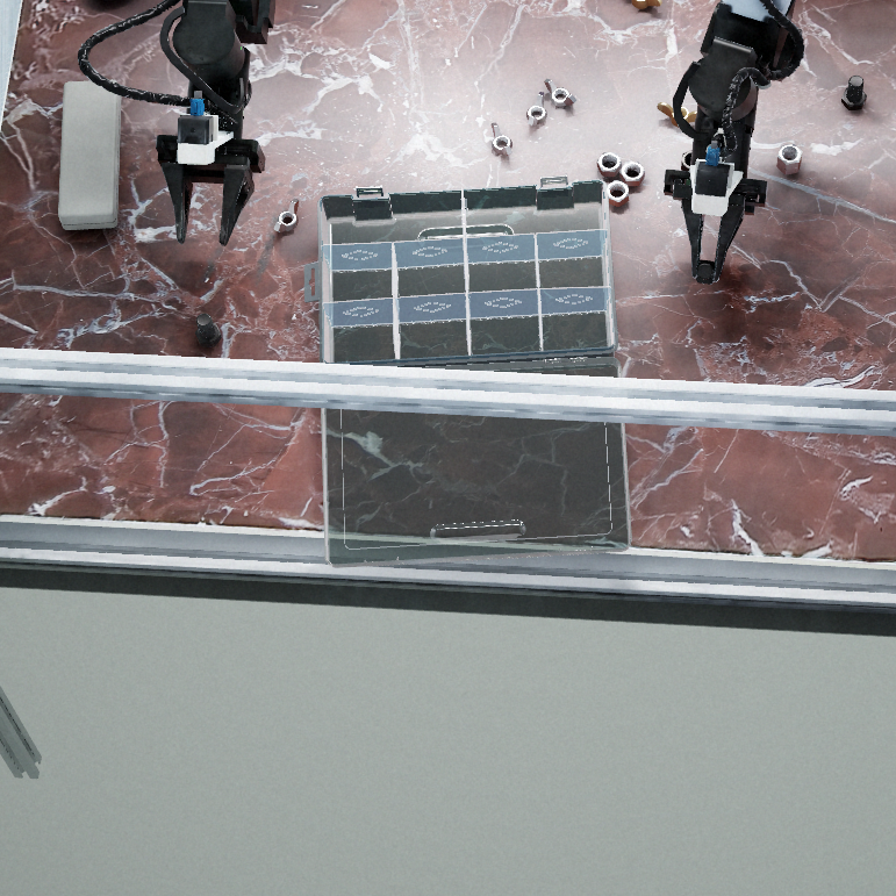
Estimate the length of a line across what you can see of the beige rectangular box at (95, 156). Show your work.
Actual size ≈ 6.1 cm
Edge pixels: (60, 155), (119, 157)
Apparent size = √((119 − 60)² + (157 − 155)²) = 59 px
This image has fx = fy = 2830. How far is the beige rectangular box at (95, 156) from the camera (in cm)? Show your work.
Distance = focal length × actual size ÷ apparent size = 2830 × 6.1 ÷ 59 = 292.6 cm
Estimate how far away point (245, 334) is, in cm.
289.4
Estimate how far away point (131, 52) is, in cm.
305.4
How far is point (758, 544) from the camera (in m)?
2.771
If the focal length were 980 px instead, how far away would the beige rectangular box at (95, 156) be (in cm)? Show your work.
Distance = focal length × actual size ÷ apparent size = 980 × 6.1 ÷ 59 = 101.3 cm
